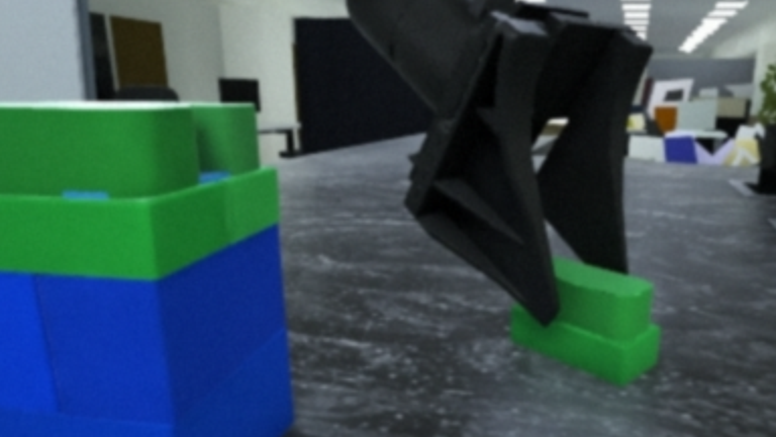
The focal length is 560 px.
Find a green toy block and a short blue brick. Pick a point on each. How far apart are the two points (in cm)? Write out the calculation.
Green toy block: pixel (5, 197), depth ~ 13.0 cm
Short blue brick: pixel (144, 326), depth ~ 13.4 cm
Offset across the image ~ 4.3 cm
Depth offset = 13.4 - 13.0 = 0.4 cm
Straight-line distance = sqrt(offset across the image**2 + depth offset**2) = sqrt(4.3**2 + 0.4**2) = 4.3 cm
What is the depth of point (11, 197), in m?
0.130
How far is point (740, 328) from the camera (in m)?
0.297
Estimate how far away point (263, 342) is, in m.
0.184
